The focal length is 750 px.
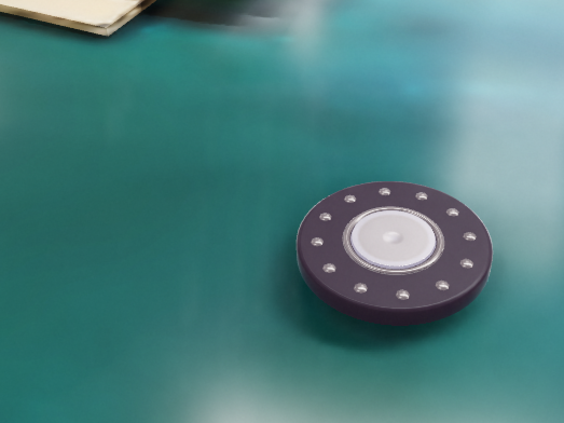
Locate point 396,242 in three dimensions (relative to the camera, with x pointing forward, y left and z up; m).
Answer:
(0.161, -0.025, -0.007)

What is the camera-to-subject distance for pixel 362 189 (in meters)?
0.176

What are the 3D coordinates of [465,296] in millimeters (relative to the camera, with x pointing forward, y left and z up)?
(149, -37, -17)

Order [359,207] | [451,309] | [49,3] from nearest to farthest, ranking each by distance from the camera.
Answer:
[451,309], [359,207], [49,3]

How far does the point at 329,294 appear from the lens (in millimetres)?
152

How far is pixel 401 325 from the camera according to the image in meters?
0.149

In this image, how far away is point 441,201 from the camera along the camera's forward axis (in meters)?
0.171

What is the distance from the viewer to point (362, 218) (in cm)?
16.7

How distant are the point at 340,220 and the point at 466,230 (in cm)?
2.7

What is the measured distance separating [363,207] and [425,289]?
0.092ft

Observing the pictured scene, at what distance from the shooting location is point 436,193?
0.569 ft

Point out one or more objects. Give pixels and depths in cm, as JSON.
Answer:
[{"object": "black disc", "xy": [432, 259], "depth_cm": 15.6}]

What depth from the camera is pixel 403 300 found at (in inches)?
5.85

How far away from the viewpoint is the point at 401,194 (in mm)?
174

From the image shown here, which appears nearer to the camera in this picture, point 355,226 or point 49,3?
point 355,226

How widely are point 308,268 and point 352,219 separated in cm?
1.8
